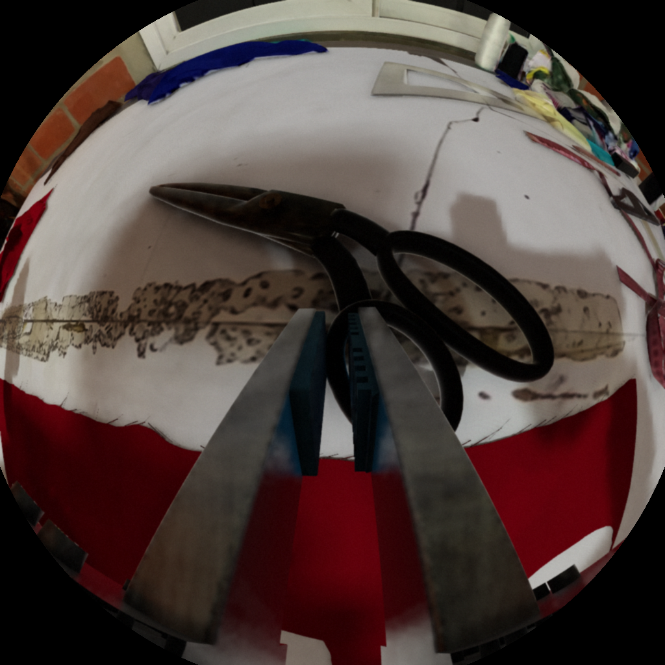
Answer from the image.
**Question:** What's the range from the camera to the spot at column 339, row 595 in centimeters? Answer in JSON.
**Answer:** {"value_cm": 7.4}

**Question:** Along the viewing direction, how far away is the set square located at column 393, row 80 in centimeters? Answer in JSON.
**Answer:** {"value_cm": 17.0}

**Question:** What distance is the spot at column 152, row 191 from the camera at in centimeters? Answer in JSON.
**Answer:** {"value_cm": 13.1}

**Question:** Depth to the dark metal scissors located at column 299, row 224, please. (Unit: centimeters) Answer in JSON.
**Answer:** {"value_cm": 9.6}

**Question:** Hey, which is nearer the camera, the spot at column 552, row 478 or the spot at column 413, row 573? Answer in JSON.
**Answer:** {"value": "spot at column 413, row 573"}

